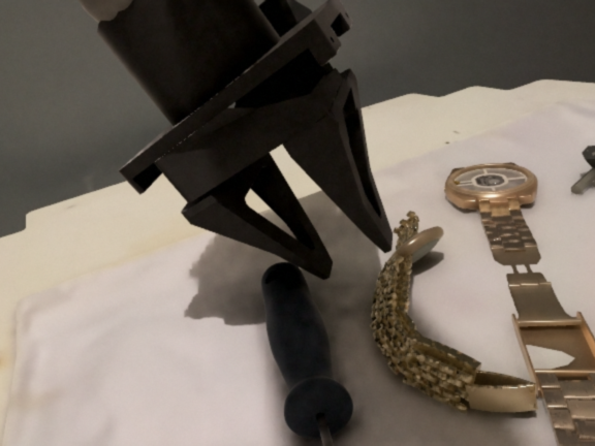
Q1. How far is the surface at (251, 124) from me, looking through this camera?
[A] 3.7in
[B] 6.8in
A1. B

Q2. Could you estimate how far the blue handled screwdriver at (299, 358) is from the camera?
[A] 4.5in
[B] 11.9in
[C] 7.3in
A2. C

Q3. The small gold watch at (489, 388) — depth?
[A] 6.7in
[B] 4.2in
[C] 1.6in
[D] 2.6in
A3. A

